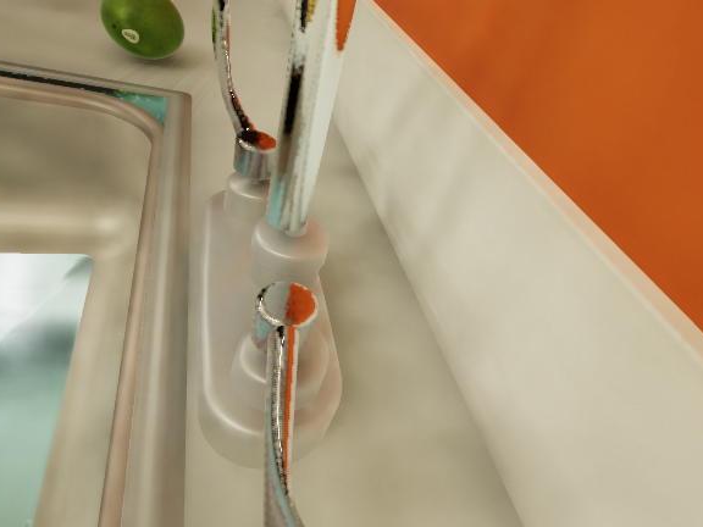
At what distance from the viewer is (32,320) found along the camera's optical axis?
0.305 m

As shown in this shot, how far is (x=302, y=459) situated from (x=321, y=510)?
20 millimetres

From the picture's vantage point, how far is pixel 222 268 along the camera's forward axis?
0.189 m

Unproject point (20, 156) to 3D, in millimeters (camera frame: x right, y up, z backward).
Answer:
(-240, 78, -332)

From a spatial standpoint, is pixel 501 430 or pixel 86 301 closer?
pixel 501 430

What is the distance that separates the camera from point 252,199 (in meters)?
0.206

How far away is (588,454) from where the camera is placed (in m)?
0.131

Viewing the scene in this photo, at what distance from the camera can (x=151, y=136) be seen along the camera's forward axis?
303 millimetres

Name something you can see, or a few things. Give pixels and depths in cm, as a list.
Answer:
- faucet handle [282,331]: 12.1 cm
- faucet spout [321,40]: 11.9 cm

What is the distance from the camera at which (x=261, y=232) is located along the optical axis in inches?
6.82

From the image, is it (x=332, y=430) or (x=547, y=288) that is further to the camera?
(x=332, y=430)

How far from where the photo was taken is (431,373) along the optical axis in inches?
8.11

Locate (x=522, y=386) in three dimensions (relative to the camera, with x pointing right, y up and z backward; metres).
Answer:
(0.071, -0.050, -0.161)

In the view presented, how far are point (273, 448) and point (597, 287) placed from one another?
4.35 inches

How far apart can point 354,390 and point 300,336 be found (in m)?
0.073

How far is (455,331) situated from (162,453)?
135mm

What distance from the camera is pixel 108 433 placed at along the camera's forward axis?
0.250 metres
